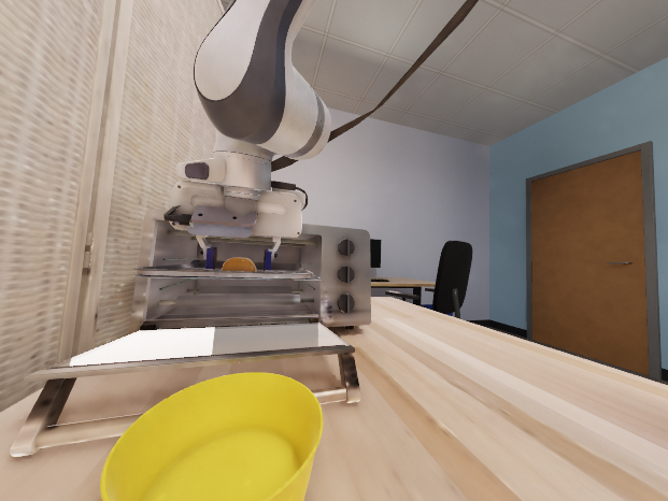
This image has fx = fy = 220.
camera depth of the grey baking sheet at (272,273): 0.328 m.
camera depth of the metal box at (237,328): 0.357 m.
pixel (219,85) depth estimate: 0.188 m.
